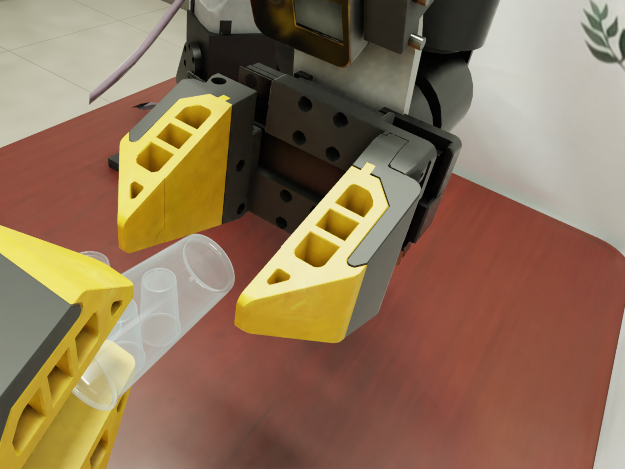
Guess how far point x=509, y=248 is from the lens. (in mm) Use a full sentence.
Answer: The z-distance from the camera to point x=509, y=248 is 573 mm.
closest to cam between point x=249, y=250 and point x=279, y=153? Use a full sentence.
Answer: Of point x=249, y=250 and point x=279, y=153, the one in front from the camera's view is point x=279, y=153.
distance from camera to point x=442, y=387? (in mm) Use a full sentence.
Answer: In camera coordinates, point x=442, y=387 has a depth of 424 mm.
